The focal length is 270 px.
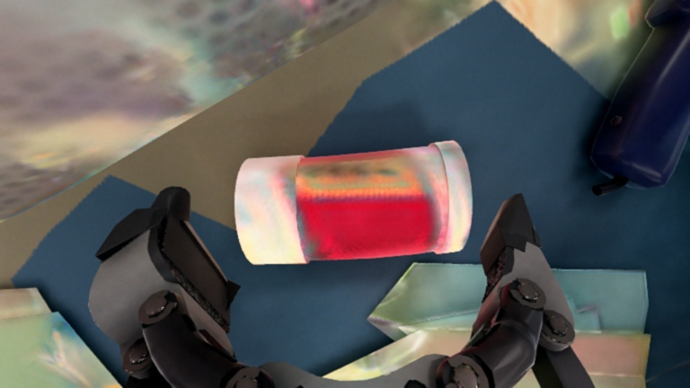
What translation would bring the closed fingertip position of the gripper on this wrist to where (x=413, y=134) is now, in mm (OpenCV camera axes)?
(36, -32, 19)

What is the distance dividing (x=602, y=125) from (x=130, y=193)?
26.2cm

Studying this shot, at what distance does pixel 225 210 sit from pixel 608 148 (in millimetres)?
204

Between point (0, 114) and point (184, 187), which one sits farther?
point (184, 187)

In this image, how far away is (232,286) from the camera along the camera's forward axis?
120 mm

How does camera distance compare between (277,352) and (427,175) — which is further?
(277,352)

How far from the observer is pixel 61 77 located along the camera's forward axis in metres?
0.087

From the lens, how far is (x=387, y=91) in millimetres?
146

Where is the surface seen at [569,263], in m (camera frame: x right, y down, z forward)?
(0.130, 0.040, 0.155)

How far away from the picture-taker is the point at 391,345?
15.6 cm

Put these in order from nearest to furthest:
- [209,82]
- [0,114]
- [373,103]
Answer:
[0,114]
[209,82]
[373,103]

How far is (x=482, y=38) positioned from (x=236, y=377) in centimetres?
17.8

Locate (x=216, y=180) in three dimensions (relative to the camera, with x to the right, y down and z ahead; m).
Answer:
(-0.073, -0.007, 0.152)

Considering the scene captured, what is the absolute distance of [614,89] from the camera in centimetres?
14.5

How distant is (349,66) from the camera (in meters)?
0.145

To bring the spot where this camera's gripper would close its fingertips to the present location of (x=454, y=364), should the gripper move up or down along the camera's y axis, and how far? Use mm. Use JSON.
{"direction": "down", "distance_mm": 37}

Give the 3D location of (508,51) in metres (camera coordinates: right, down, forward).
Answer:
(0.088, -0.077, 0.144)

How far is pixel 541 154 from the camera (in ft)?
0.489

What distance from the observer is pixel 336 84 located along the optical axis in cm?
14.6

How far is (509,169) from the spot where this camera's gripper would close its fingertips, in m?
0.094

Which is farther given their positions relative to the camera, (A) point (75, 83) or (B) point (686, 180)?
(B) point (686, 180)

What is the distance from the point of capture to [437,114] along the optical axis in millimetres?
147

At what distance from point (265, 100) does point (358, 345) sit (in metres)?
0.152

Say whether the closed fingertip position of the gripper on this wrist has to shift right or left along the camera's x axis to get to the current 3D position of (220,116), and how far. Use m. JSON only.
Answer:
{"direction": "left", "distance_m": 0.071}

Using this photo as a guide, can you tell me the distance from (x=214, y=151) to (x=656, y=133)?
0.221 meters

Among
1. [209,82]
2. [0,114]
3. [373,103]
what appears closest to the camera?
[0,114]

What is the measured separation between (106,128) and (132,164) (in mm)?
35
